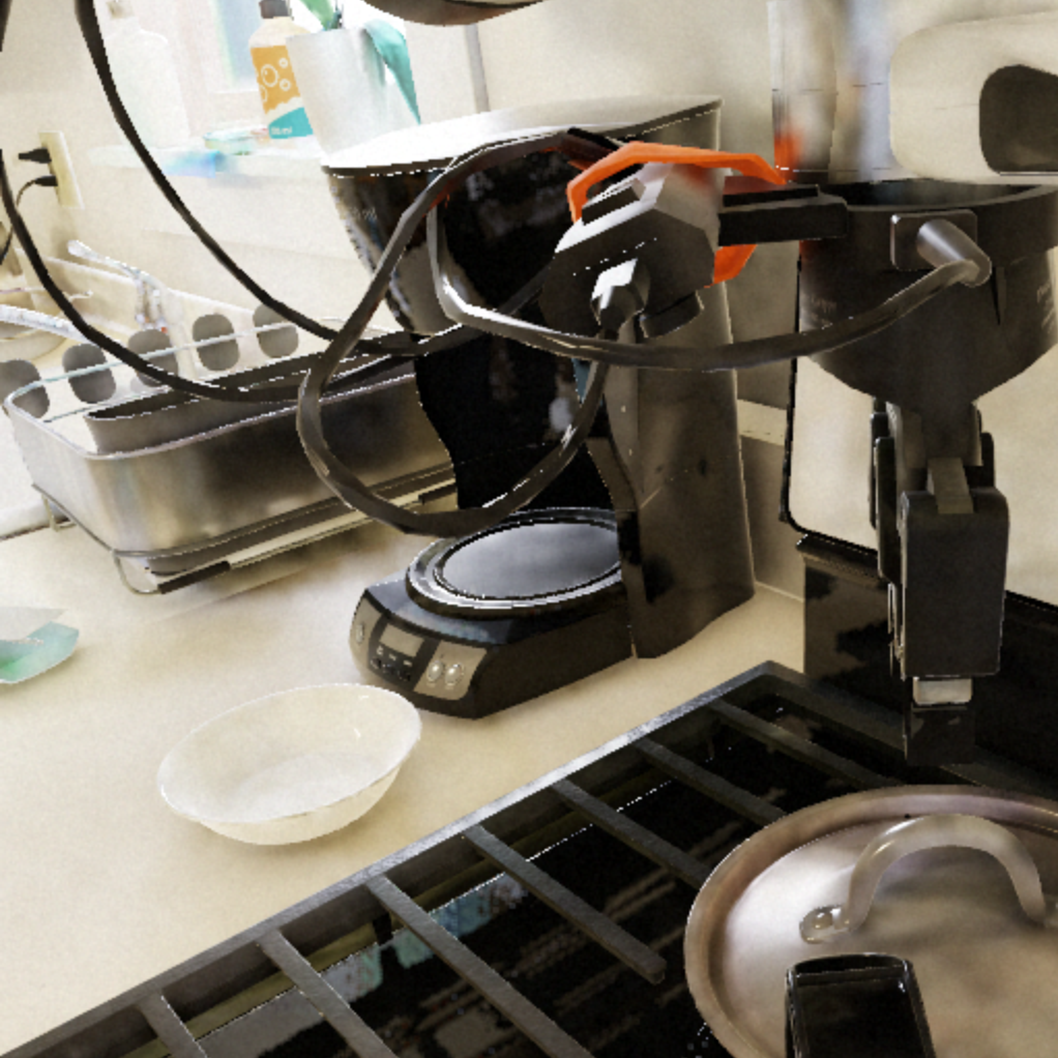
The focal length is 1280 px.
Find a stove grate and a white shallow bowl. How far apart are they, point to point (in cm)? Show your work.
Stove grate: pixel (841, 711), depth ~ 65.6 cm
White shallow bowl: pixel (332, 736), depth ~ 73.3 cm
Offset in the image plane ~ 28.1 cm
Depth offset = 73.3 - 65.6 = 7.7 cm
Straight-line distance = sqrt(offset in the image plane**2 + depth offset**2) = sqrt(28.1**2 + 7.7**2) = 29.1 cm
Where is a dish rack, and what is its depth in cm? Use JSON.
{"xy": [226, 471], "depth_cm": 89.8}
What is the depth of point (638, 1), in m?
0.856
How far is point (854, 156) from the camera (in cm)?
33.0
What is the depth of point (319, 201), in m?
1.316
